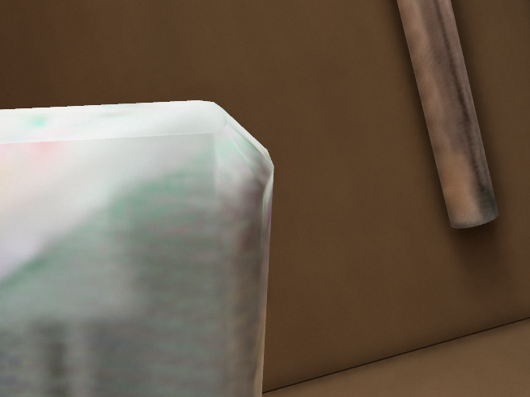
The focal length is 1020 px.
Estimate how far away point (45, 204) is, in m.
0.06
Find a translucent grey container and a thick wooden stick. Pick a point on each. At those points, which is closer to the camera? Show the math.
Translucent grey container: at (9, 233), depth ≈ 5.5 cm
Thick wooden stick: at (435, 71), depth ≈ 22.2 cm
Compare the depths: 5.5 < 22.2
Answer: translucent grey container
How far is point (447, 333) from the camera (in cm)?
25.4
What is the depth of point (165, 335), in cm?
6.0
